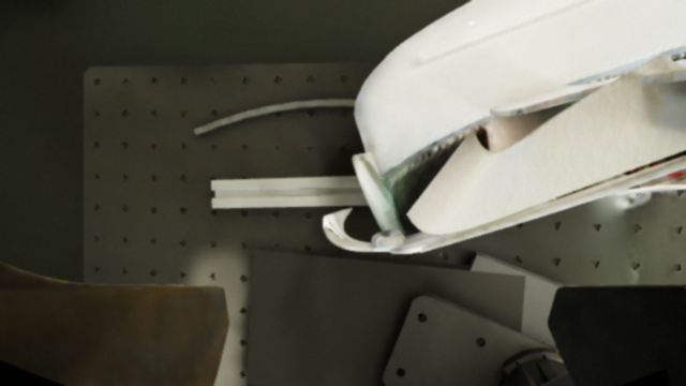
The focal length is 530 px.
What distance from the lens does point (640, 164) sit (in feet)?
0.480

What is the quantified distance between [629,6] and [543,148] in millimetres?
116

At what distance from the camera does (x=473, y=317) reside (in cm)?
34.3

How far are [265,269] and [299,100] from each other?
0.128 m

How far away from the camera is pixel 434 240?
0.235m

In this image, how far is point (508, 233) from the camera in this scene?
0.375 meters

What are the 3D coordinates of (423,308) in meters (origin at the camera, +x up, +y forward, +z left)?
(-0.076, 0.349, -0.053)

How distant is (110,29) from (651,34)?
38.9 centimetres

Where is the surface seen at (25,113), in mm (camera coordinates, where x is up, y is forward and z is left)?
(68, 455, 272)

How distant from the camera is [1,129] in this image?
0.460 m

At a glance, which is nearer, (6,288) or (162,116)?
(6,288)

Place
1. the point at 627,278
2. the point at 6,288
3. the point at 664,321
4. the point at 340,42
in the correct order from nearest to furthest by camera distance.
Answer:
the point at 6,288, the point at 664,321, the point at 627,278, the point at 340,42

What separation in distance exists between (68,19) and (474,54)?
0.355 metres

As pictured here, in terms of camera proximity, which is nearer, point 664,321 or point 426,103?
point 664,321

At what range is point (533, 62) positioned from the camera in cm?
25.5

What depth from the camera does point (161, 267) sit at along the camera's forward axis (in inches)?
16.75

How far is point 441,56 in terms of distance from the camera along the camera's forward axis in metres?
0.262
